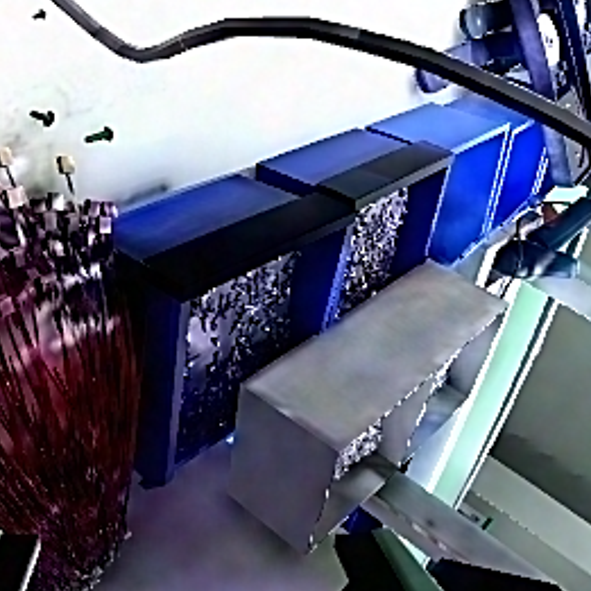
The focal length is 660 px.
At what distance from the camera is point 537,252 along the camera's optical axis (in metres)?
0.705

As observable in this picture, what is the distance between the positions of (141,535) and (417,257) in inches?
10.16

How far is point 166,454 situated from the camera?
305 mm

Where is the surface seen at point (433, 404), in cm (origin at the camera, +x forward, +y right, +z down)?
(47.0, 10.1, 7.6)

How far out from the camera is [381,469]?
0.412m

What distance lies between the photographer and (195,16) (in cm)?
29.1

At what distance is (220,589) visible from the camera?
0.348 m

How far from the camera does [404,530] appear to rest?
1.307 ft

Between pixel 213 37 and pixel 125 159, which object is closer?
pixel 213 37

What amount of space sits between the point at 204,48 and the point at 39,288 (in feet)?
0.485

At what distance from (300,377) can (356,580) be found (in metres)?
0.236

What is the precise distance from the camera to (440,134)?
1.474ft

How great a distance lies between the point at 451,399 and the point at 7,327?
1.139ft

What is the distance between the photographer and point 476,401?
1227 millimetres

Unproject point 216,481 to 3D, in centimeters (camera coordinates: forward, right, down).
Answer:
(41.9, -5.1, 12.1)
